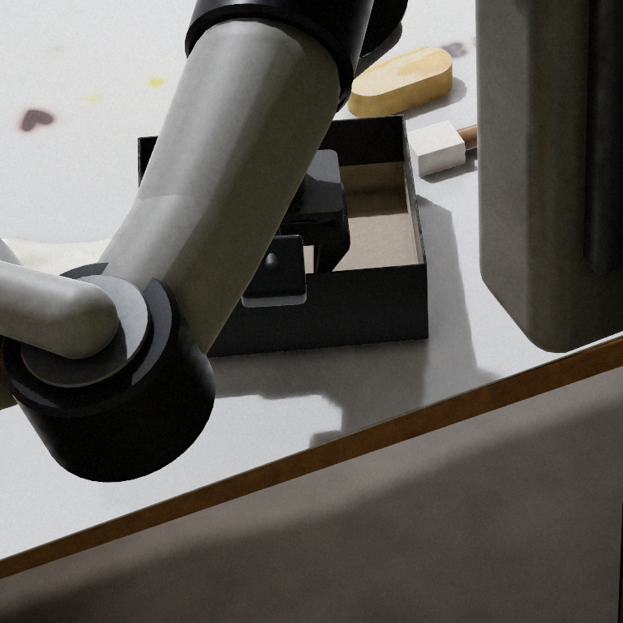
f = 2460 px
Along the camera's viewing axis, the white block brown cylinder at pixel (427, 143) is 1.82m out.
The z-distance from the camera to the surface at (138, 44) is 1.97m.
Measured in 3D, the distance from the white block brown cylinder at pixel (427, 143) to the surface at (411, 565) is 0.80m.
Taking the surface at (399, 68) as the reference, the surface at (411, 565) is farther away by 0.64m.
